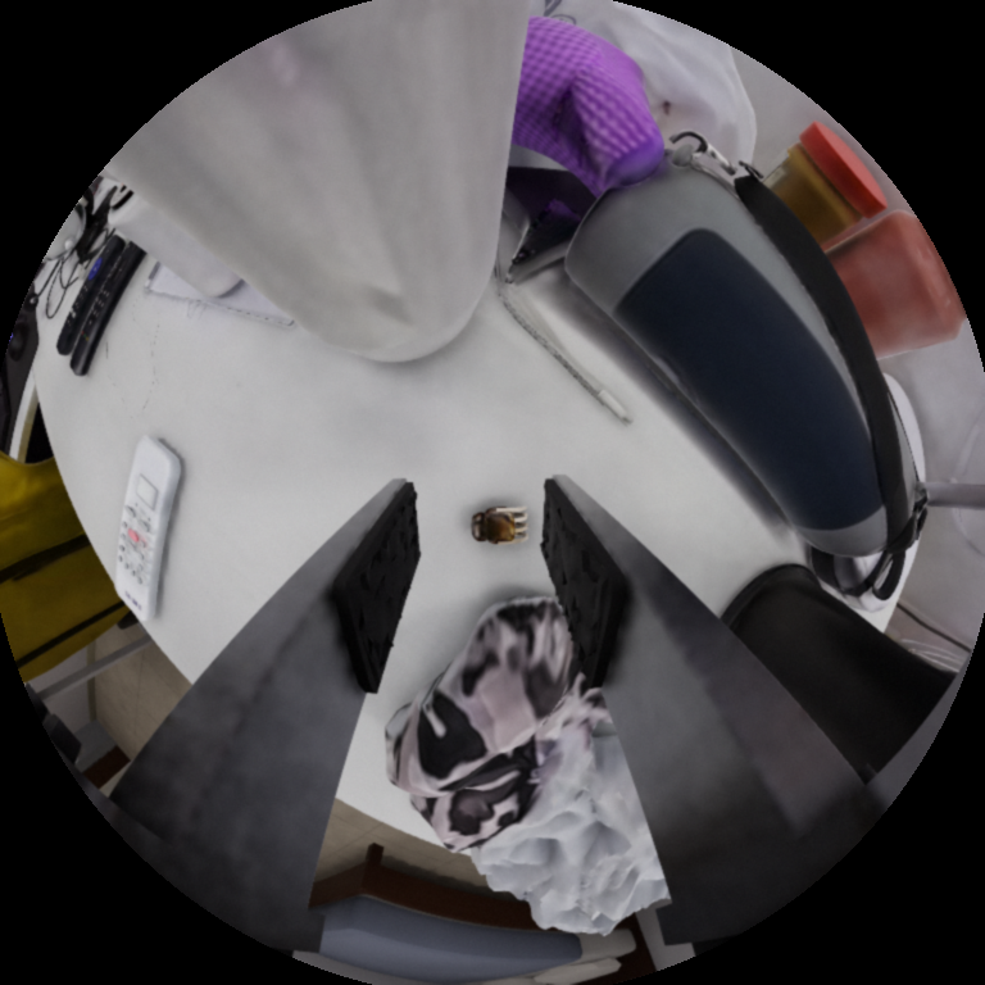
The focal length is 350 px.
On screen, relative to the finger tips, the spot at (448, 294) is higher.
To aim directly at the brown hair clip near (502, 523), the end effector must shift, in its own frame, down.
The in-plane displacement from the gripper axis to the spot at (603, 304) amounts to 5.7cm right and 7.7cm up.
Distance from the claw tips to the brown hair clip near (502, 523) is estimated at 7.0cm.
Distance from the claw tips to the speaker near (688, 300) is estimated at 10.8cm.
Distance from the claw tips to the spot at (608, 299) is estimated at 11.4cm.
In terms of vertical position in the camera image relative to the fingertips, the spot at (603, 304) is further up.
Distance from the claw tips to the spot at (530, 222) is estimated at 16.2cm.
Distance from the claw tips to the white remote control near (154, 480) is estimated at 22.5cm.
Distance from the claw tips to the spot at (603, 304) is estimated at 12.0cm.
